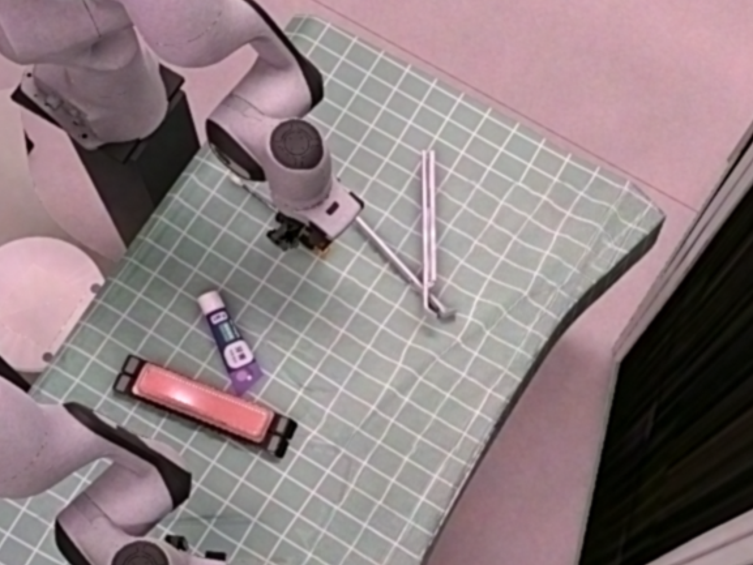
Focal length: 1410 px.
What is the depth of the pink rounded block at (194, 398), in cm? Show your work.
Actual size ≈ 19.6 cm
Endpoints: (141, 377), (266, 426)
Size in the image = √((266 − 141)² + (426 − 377)²) = 134 px
Depth = focal length × actual size ÷ size in the image = 1410 × 19.6 ÷ 134 = 206.2 cm
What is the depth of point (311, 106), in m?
1.94
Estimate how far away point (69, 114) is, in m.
2.15
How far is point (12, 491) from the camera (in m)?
1.56
